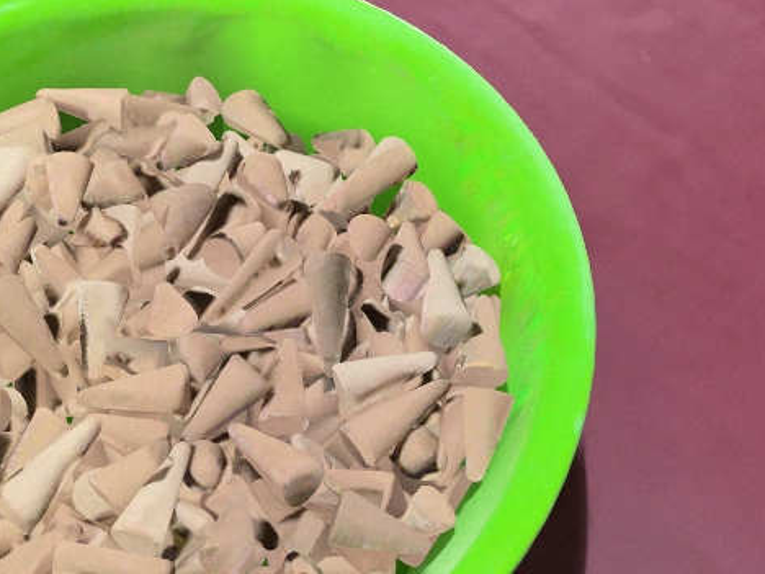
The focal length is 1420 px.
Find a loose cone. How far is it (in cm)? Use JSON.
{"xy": [329, 293], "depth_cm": 47.2}
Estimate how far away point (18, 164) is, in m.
0.508
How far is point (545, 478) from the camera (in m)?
0.412
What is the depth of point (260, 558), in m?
0.465
